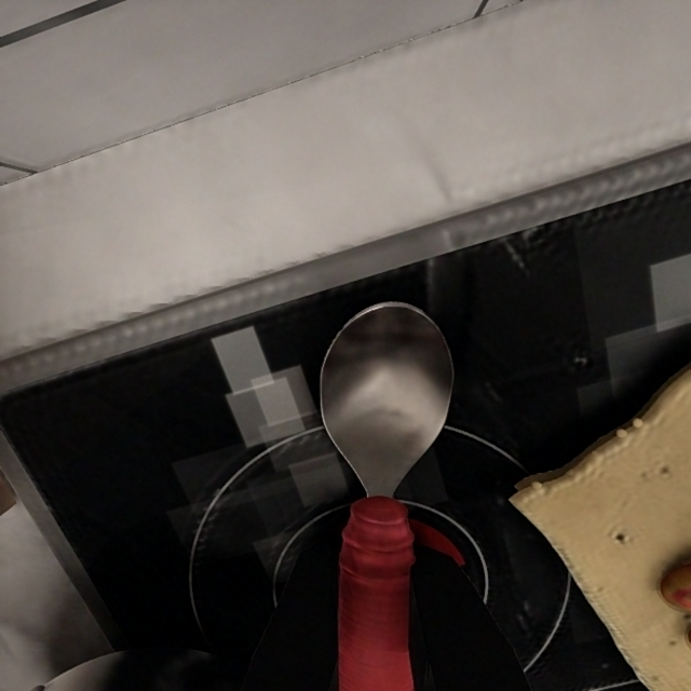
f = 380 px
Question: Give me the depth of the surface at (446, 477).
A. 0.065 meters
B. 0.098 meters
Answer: B

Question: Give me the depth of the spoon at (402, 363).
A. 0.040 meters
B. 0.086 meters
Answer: B

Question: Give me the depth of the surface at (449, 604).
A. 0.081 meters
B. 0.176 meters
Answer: A

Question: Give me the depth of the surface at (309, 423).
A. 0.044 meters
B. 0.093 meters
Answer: B

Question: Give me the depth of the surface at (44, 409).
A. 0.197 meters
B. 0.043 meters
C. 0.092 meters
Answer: C

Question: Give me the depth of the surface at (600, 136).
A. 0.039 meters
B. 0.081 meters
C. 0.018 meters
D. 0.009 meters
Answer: B

